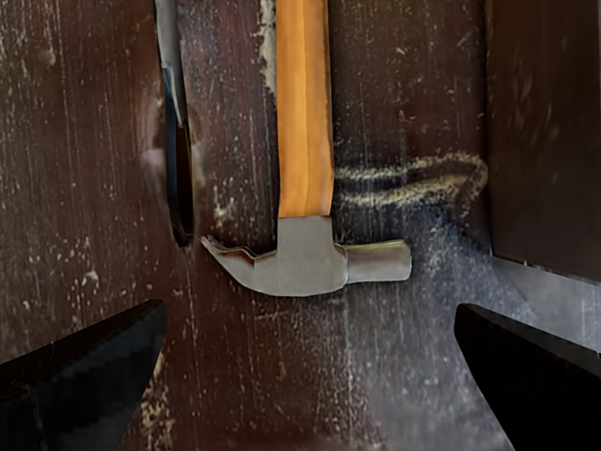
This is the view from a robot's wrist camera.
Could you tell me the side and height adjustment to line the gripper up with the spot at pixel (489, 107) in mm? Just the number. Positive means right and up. (114, 65)
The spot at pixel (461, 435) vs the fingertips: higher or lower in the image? lower
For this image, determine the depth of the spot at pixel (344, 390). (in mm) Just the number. 237
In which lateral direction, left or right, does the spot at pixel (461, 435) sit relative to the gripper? right
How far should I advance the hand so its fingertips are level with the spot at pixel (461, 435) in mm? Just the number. 94
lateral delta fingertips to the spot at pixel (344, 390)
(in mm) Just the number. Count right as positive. 31
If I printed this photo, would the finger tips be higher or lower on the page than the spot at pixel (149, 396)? higher
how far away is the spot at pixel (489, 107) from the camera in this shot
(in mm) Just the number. 219
